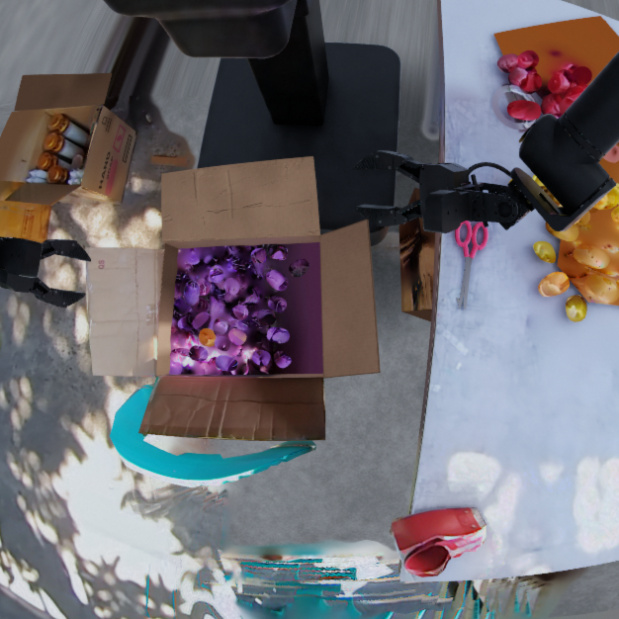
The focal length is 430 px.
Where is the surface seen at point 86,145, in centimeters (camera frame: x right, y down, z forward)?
(-82.4, -58.3, 133.6)

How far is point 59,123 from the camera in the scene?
134.6 cm

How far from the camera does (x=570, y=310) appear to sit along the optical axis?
2.075ft

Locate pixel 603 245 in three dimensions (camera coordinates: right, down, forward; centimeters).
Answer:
(53.8, -10.9, 64.6)

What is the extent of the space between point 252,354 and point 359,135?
2.188ft

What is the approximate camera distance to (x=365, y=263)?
77.6 centimetres

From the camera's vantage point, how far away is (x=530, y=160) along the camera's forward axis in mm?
462

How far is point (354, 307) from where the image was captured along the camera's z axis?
79.6cm

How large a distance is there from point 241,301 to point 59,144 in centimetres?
105.3

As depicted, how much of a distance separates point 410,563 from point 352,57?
1.295m

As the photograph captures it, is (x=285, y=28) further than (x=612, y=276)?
No

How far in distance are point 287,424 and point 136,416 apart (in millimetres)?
317

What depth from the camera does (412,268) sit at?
47.16 inches

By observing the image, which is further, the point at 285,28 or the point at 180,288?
the point at 180,288

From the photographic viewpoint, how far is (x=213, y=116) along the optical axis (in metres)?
1.171

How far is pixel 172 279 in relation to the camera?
95.8 cm

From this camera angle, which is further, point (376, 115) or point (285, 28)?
point (376, 115)
